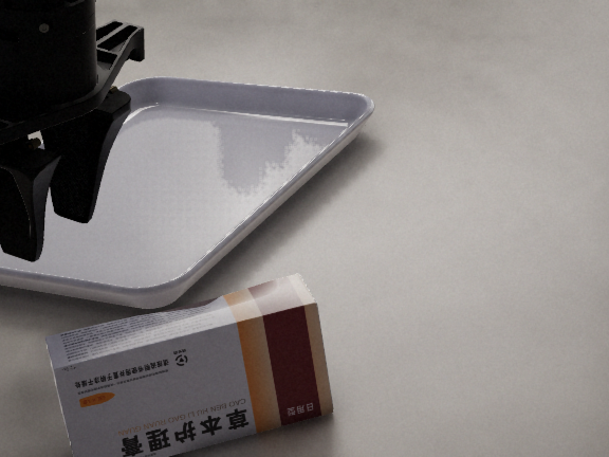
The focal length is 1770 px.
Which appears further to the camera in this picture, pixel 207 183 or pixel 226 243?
pixel 207 183

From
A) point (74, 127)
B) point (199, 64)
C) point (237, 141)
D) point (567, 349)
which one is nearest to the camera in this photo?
point (567, 349)

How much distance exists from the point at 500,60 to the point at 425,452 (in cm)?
45.1

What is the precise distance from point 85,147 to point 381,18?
40.2cm

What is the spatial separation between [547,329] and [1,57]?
29.8cm

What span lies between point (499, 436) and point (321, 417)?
0.282 ft

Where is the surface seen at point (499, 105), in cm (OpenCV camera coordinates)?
(12.3, -7.7, 111.6)

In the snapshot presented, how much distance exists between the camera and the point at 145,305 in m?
0.935

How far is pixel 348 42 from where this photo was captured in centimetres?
124.9

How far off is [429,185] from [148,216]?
6.47 inches

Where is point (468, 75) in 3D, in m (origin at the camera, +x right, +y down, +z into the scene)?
(0.108, -0.100, 1.165)

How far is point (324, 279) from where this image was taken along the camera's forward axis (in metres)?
0.944

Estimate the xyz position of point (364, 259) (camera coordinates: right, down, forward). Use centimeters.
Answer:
(3.2, 1.7, 95.8)

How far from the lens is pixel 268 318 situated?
79.6 centimetres

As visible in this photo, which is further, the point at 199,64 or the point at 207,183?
the point at 199,64

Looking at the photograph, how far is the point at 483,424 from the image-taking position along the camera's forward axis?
80.2 centimetres

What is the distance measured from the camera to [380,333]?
886 millimetres

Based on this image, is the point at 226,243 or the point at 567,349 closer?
the point at 567,349

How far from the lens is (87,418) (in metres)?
0.793

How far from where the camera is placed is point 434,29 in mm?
1249

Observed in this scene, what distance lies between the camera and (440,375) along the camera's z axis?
0.844m

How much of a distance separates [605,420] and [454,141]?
12.62 inches

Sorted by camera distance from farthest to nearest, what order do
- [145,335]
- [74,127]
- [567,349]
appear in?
[74,127] > [567,349] > [145,335]
